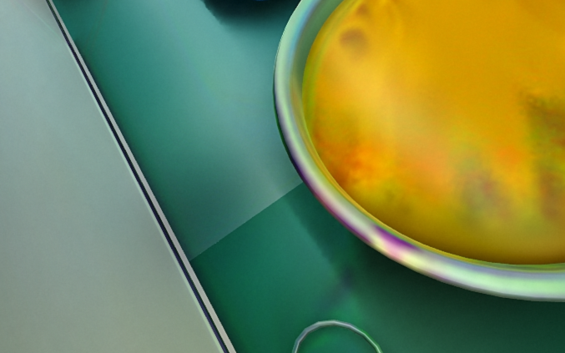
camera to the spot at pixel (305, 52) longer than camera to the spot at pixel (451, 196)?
yes
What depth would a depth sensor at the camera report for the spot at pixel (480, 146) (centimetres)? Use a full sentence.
Along the camera's viewing axis, the spot at pixel (480, 146) is 14.9 cm out.
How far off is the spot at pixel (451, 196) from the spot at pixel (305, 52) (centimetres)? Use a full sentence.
Between the spot at pixel (305, 52) and the spot at pixel (451, 196), the distance is 10.2 cm.
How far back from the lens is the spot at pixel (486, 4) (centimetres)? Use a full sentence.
The camera is separated from the spot at pixel (486, 4) by 16.9 cm.
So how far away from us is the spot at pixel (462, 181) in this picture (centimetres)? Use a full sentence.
The z-distance from the camera to the spot at pixel (462, 181) is 14.7 cm.
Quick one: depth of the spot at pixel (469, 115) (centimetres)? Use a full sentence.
From where the picture was taken, the spot at pixel (469, 115) is about 15.3 cm away.
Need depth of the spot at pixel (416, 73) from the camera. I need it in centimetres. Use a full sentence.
The camera's distance to the spot at pixel (416, 73) comes out to 16.3 cm.
